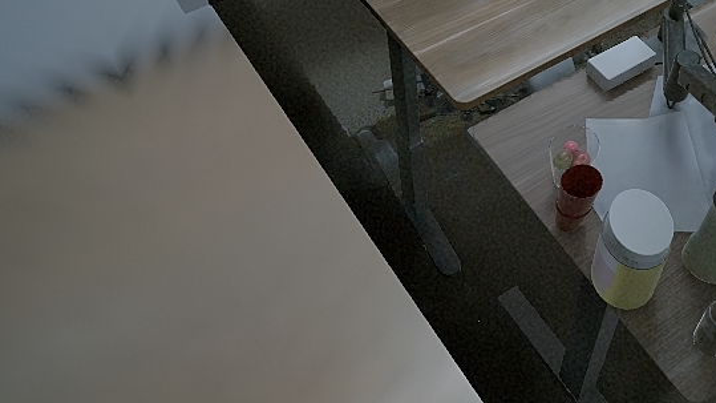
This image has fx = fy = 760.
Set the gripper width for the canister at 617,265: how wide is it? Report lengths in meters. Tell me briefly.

Best guess: 0.11 m.

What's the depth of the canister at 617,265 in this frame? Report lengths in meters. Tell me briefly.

Roughly 1.24 m.

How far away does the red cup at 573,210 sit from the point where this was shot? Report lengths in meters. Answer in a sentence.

The camera is 1.38 m from the red cup at 573,210.

